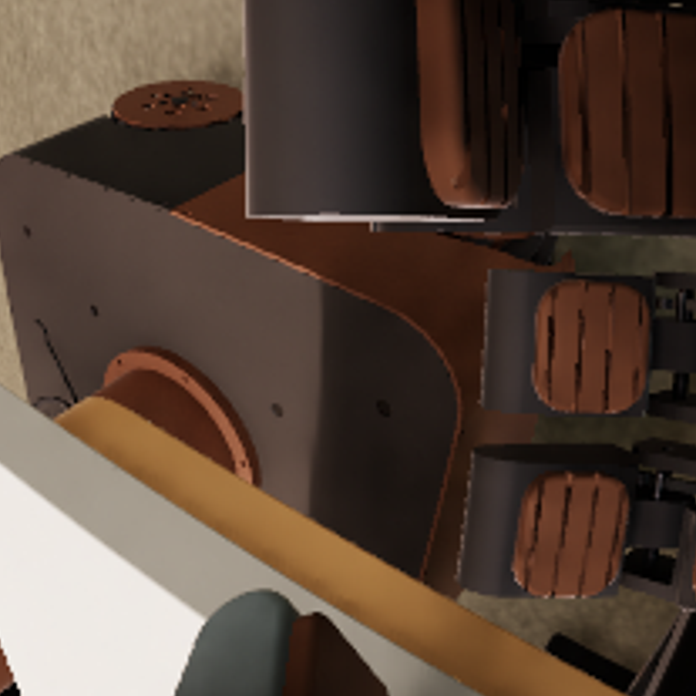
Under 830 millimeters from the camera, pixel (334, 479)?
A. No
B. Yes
B. Yes
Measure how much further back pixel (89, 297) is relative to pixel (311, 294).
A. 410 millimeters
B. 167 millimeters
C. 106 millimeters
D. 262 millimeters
B. 167 millimeters
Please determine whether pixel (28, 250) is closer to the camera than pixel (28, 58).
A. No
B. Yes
B. Yes
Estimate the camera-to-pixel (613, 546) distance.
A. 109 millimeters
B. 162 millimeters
A. 109 millimeters
